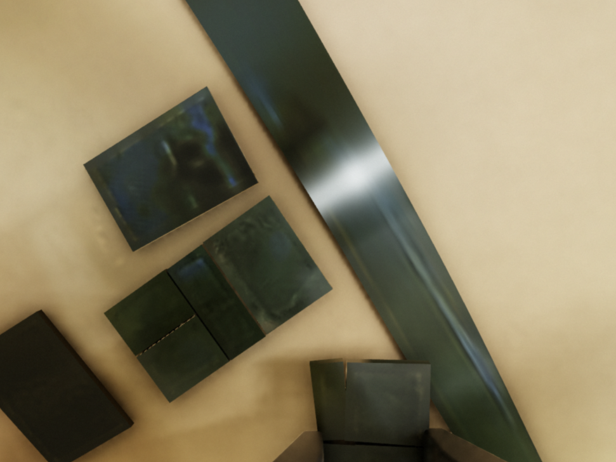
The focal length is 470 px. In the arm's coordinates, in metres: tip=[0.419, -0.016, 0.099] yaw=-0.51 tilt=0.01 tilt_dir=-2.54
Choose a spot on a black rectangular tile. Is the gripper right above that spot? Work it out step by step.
Black rectangular tile: at (60, 407)
Where the gripper would land: (355, 404)
Gap right in the image ≈ -0.079 m
Gap up in the image ≈ 0.002 m
Image right, in the arm's axes = (cos(yaw), sin(yaw)) = (cos(-0.51), sin(-0.51)) = (0.873, -0.488)
Image up, in the arm's axes = (-sin(yaw), cos(yaw)) = (0.488, 0.873)
Move = gap right × image right + gap up × image up = -0.079 × (0.873, -0.488) + 0.002 × (0.488, 0.873) = (-0.068, 0.040) m
Target = tip + move = (0.419, -0.016) + (-0.068, 0.040) = (0.351, 0.024) m
Length of the move = √((-0.068)² + 0.040²) = 0.079 m
Lined up (within 0.02 m)? 0.079 ≥ 0.02, so no
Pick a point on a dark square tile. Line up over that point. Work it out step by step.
Dark square tile: at (269, 295)
Where the gripper would land: (355, 404)
Gap right in the image ≈ -0.022 m
Gap up in the image ≈ 0.031 m
Image right, in the arm's axes = (cos(yaw), sin(yaw)) = (cos(-0.51), sin(-0.51)) = (0.873, -0.488)
Image up, in the arm's axes = (-sin(yaw), cos(yaw)) = (0.488, 0.873)
Move = gap right × image right + gap up × image up = -0.022 × (0.873, -0.488) + 0.031 × (0.488, 0.873) = (-0.004, 0.038) m
Target = tip + move = (0.419, -0.016) + (-0.004, 0.038) = (0.415, 0.022) m
Length of the move = √((-0.004)² + 0.038²) = 0.038 m
Lined up to begin with (within 0.02 m)? 0.038 ≥ 0.02, so no
